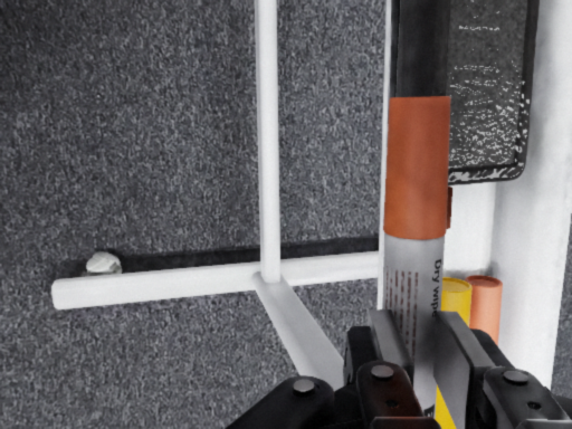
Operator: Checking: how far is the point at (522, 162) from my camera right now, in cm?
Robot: Approximately 22.2 cm.
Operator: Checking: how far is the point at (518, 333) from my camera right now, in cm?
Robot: Approximately 26.0 cm.
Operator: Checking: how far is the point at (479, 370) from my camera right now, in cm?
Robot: Approximately 12.2 cm.
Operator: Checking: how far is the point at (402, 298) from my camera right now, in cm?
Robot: Approximately 15.3 cm.
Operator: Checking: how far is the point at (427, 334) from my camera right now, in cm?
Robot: Approximately 15.5 cm.
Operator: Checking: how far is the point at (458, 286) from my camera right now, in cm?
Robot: Approximately 25.2 cm.
